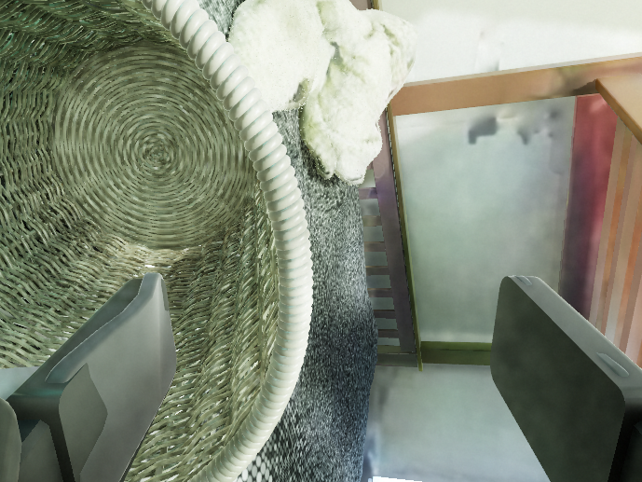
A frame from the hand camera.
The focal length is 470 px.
From the viewpoint, the cream blanket at x=291, y=51 is farther than the wicker trash can at x=118, y=130 by approximately 13.1 inches.
From the viewpoint, the surface at x=429, y=50 is farther than the surface at x=156, y=392 by approximately 47.6 inches.
From the viewpoint, the surface at x=298, y=43 is farther than the surface at x=144, y=159 by approximately 13.6 inches.
From the viewpoint, the surface at x=387, y=343 is farther than the surface at x=31, y=227 by approximately 63.1 inches.
The distance from the camera to the surface at x=499, y=20 is 47.6 inches.
The cream blanket at x=291, y=51 and the surface at x=144, y=159 are 16.1 inches apart.
